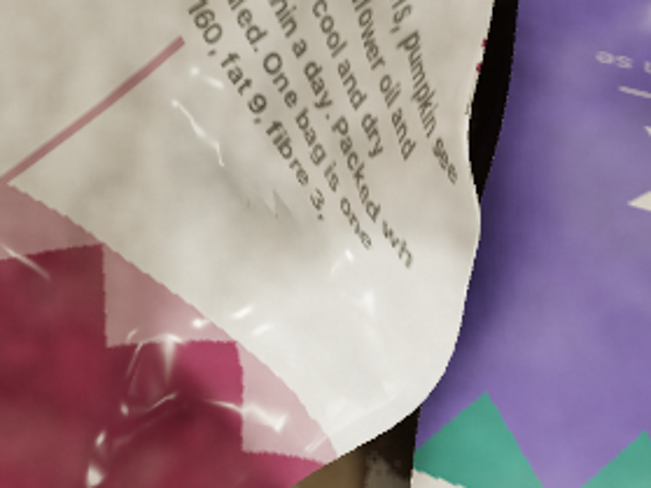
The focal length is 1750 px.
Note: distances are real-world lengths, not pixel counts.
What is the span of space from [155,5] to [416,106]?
0.077 ft

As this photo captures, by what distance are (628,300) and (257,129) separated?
0.117ft

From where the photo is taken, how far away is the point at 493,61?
0.165 m

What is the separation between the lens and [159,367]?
0.149 meters

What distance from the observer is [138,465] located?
15.0 centimetres

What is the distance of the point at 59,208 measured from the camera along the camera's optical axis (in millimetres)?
148

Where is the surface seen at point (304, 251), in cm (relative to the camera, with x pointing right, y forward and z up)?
(-0.2, 14.9, -0.1)

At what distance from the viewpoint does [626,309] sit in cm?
15.3

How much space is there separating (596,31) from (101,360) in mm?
51

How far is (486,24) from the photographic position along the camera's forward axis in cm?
14.0

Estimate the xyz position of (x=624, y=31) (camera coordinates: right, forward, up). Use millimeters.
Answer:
(26, 153, 19)

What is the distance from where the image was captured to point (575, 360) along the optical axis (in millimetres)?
155

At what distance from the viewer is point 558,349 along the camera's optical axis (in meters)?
0.155

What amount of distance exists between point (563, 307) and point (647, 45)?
0.96 inches

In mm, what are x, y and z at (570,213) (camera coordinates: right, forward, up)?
(22, 154, 3)

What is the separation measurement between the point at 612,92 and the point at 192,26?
0.122 feet

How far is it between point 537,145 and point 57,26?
1.69 inches

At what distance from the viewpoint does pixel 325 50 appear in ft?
0.490
